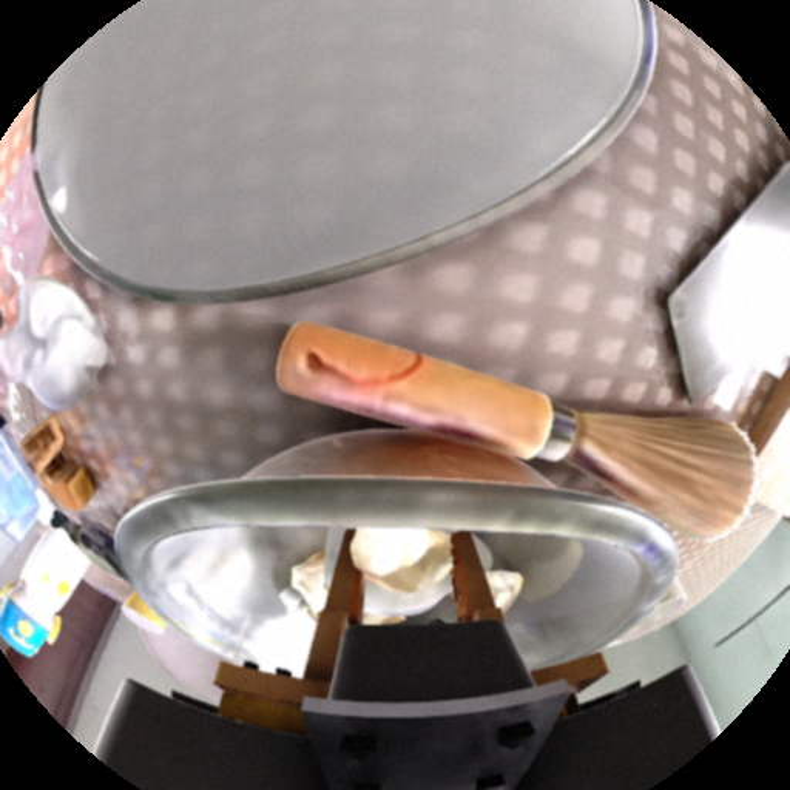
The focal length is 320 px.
Moving straight along its axis, the tool tip reaches the level of the cleaver after 3.0 cm.
Measured at the fingertips, my distance to the straw brush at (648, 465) is 10.4 cm.
Relative to the end effector, the cleaver falls on the right.
According to the wrist camera, the cleaver sits relative to the claw's center line at 8.9 cm up.
